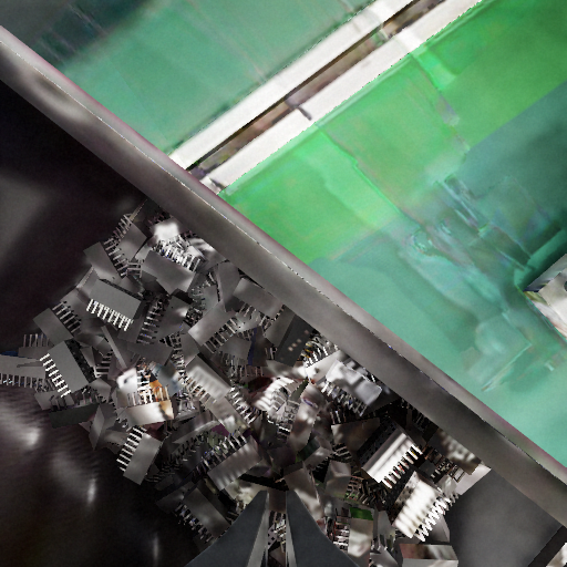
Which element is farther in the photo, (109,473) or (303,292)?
(109,473)

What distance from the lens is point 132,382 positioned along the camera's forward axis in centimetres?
12.6

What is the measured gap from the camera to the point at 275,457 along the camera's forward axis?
12.2 centimetres

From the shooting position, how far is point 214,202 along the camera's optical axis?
45mm

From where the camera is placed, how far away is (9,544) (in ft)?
0.287

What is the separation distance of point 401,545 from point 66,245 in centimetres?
18.1

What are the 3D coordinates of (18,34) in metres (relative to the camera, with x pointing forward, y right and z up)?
(0.191, -0.180, 0.169)

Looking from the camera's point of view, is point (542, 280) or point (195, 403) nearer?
point (195, 403)

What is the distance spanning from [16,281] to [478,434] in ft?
0.491

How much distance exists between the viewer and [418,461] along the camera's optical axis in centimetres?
11.8

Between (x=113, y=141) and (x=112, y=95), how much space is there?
190 mm

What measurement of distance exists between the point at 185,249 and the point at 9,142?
2.36 inches

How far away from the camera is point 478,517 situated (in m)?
0.116

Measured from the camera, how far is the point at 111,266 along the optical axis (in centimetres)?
12.3

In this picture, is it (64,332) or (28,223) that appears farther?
(64,332)

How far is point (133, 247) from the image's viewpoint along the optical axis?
123 mm

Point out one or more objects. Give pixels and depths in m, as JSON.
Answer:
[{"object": "loose connector", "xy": [358, 388], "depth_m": 0.112}]

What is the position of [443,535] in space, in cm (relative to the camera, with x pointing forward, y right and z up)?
(11.6, 6.6, -10.4)
